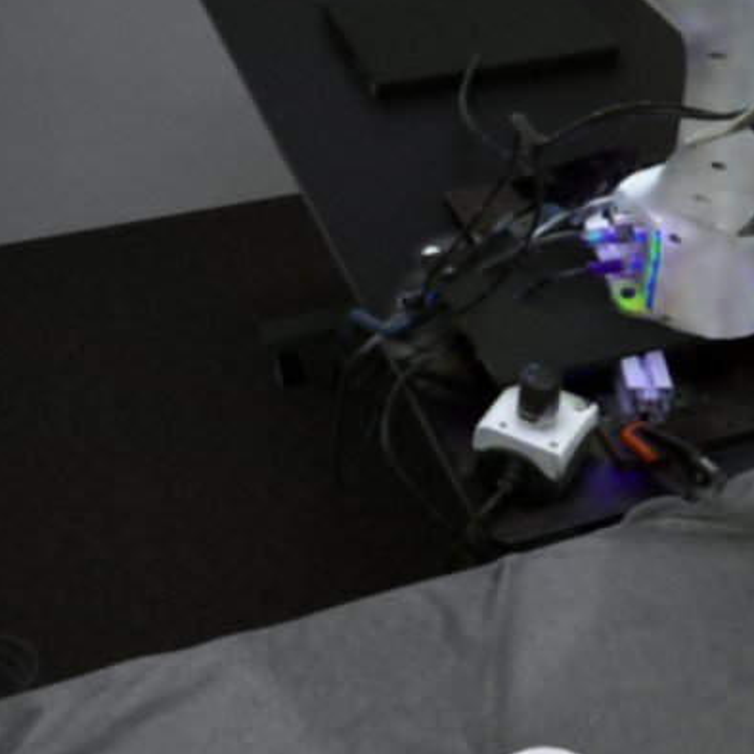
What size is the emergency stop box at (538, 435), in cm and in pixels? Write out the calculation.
True span ≈ 9.3 cm
Opposite edges: (494, 402), (579, 466)
Apparent span = √((579 - 494)² + (466 - 402)²) = 106 px
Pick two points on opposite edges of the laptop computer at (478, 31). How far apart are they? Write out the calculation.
True span ≈ 34.5 cm
Opposite edges: (344, 50), (590, 17)
Apparent span = √((590 - 344)² + (50 - 17)²) = 248 px
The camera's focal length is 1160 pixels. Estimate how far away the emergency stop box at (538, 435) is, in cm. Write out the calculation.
Distance from the camera = focal length · true span / apparent span = 1160 · 9.3 / 106 = 101.8 cm
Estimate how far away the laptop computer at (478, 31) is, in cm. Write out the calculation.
Distance from the camera = focal length · true span / apparent span = 1160 · 34.5 / 248 = 161.4 cm
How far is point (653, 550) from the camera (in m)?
0.961
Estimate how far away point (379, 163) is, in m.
1.360
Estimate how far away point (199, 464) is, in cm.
204.2
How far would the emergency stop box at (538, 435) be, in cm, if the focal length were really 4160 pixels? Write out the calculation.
Distance from the camera = focal length · true span / apparent span = 4160 · 9.3 / 106 = 365.0 cm
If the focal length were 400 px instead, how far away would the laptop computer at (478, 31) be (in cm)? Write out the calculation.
Distance from the camera = focal length · true span / apparent span = 400 · 34.5 / 248 = 55.6 cm
